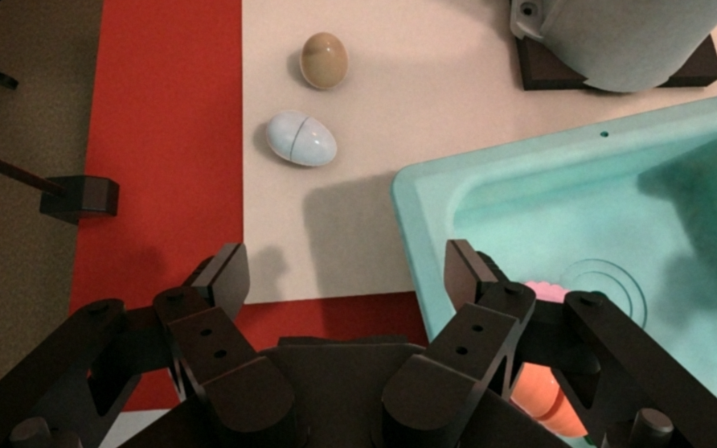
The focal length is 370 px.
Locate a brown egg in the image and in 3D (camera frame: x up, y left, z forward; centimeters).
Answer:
(332,65), at (13.4, 2.2, 31.4)

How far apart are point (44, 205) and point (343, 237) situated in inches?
9.30

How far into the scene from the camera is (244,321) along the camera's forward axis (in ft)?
0.965

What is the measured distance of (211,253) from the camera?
0.307 m

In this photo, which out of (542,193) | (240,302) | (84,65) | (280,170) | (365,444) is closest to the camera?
(365,444)

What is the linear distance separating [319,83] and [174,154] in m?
0.144

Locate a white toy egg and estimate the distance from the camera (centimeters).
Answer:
[309, 137], 29.0 centimeters

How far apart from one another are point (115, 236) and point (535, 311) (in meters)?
0.325

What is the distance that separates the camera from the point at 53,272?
1024 millimetres

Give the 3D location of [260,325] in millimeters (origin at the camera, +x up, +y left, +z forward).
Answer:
(-80, 78, 294)

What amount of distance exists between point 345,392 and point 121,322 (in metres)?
0.067

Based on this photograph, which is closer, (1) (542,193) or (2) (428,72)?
(1) (542,193)

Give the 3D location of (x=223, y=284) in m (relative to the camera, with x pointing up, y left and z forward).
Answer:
(-0.020, 0.045, 0.122)

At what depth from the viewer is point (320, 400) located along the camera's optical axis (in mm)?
71

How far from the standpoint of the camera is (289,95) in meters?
0.341

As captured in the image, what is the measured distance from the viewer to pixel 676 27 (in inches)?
10.97

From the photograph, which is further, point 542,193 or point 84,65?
point 84,65

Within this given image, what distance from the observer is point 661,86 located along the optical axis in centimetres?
34.8

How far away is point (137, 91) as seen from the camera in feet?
1.123
